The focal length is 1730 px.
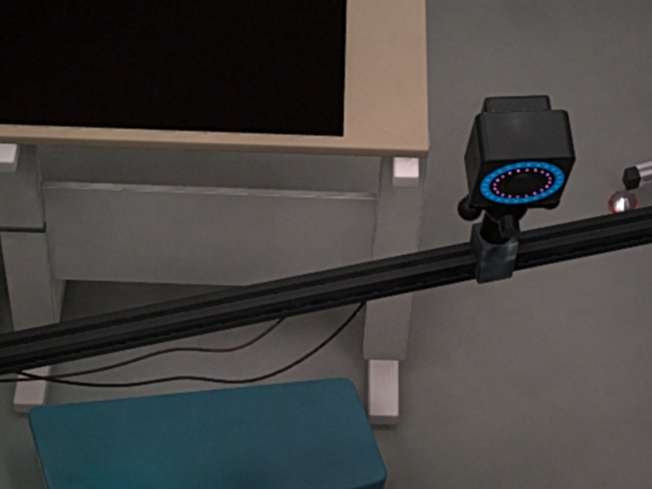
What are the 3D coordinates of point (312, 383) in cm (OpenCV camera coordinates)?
(-2.5, 27.0, 336.8)

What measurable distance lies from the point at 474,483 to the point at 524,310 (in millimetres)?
467

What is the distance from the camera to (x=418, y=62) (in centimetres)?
319.2

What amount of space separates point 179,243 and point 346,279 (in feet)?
2.986

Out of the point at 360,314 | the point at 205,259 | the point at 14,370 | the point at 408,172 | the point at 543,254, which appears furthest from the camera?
the point at 360,314

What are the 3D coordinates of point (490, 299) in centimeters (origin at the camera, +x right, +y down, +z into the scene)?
(35.5, 11.8, 372.8)

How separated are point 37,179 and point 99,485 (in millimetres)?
573

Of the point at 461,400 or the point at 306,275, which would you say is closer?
the point at 306,275

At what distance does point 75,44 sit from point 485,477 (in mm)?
1158

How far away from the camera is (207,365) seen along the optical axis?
11.741 ft

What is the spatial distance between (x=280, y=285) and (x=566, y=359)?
4.411 ft

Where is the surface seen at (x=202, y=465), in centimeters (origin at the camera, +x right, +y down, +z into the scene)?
(-23.1, 41.3, 322.8)

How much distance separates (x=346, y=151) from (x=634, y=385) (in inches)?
36.66

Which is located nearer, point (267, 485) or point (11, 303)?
point (267, 485)

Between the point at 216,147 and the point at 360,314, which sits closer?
the point at 216,147

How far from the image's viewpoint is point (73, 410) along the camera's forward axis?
3303 millimetres

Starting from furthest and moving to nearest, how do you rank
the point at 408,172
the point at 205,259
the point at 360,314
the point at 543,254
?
the point at 360,314
the point at 205,259
the point at 408,172
the point at 543,254

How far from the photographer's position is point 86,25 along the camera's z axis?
3.217 metres

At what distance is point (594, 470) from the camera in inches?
135.43

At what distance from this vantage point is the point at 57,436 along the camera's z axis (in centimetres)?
326.1

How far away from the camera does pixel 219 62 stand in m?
3.163

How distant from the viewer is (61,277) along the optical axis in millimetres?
3383

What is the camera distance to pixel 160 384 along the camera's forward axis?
3541mm
